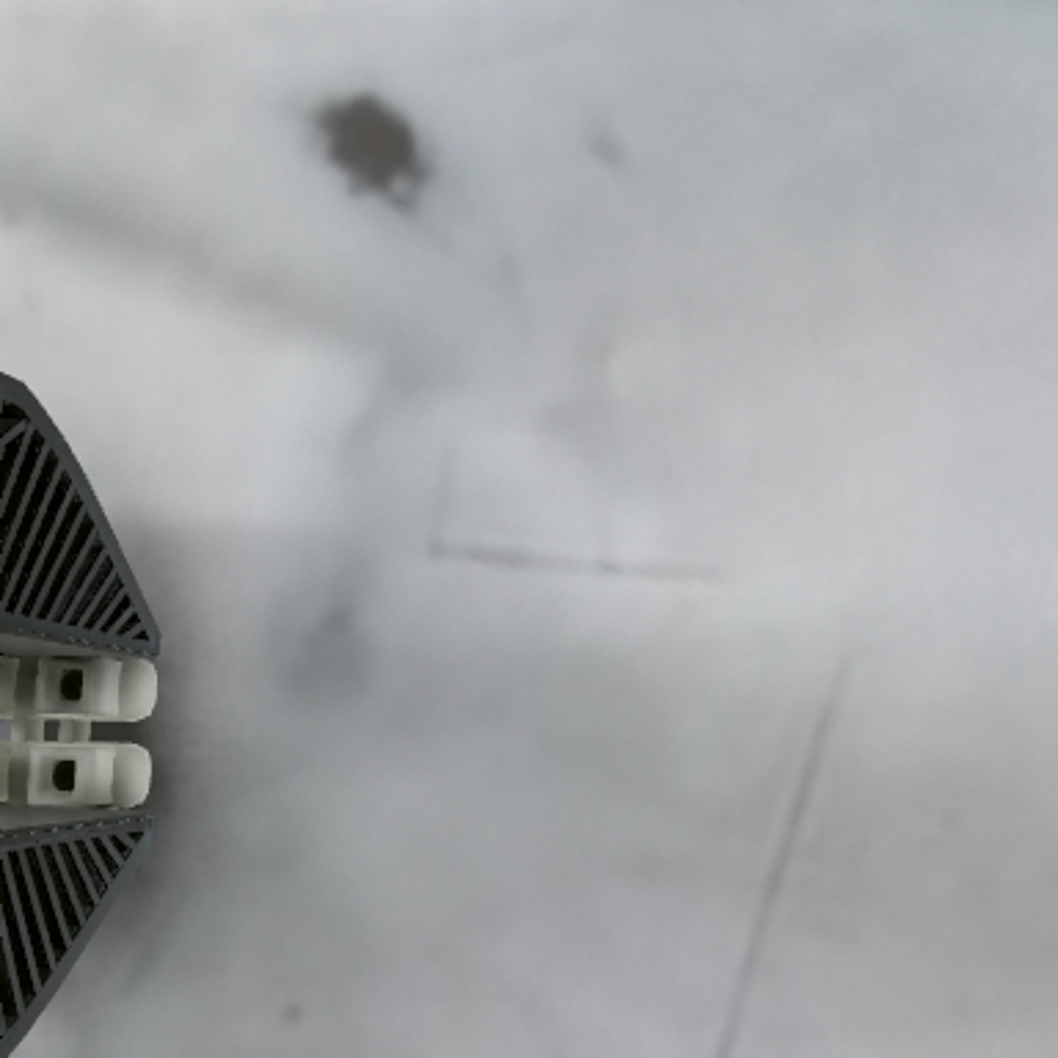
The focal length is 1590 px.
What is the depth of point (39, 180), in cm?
21.2
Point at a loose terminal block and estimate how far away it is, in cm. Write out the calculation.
Location: (50, 681)
Edges: (74, 807), (79, 656)
Apparent size = sqrt((79 - 74)^2 + (807 - 656)^2) = 151 px
True size ≈ 1.7 cm
Depth = focal length * true size / apparent size = 1590 * 1.7 / 151 = 17.9 cm
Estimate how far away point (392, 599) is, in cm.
20.1
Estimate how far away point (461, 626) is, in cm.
20.0
